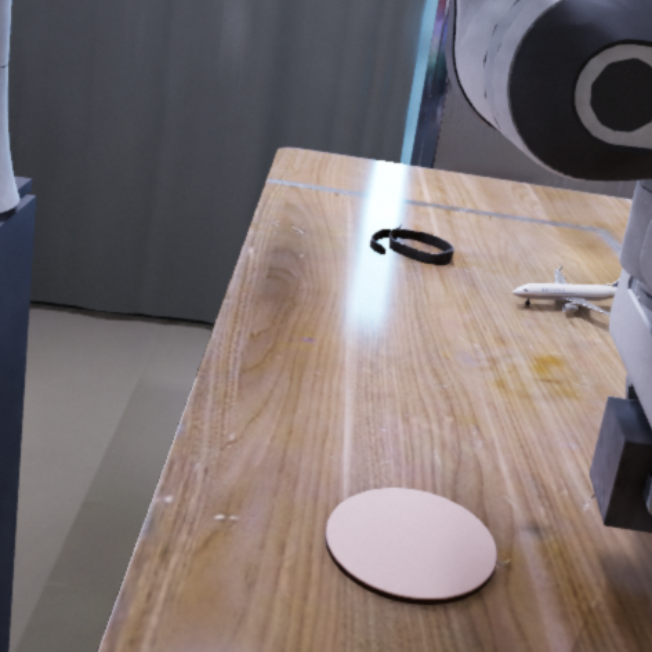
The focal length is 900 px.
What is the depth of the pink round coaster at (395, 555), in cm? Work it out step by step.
Physical span ≈ 9.7 cm
Edge pixels: (326, 525), (495, 567)
Apparent span = √((495 - 326)² + (567 - 525)²) = 174 px
Depth = focal length · physical span / apparent span = 900 · 9.7 / 174 = 50.2 cm
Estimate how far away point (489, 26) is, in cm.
45.2
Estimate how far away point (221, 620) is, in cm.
43.2
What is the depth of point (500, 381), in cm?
73.6
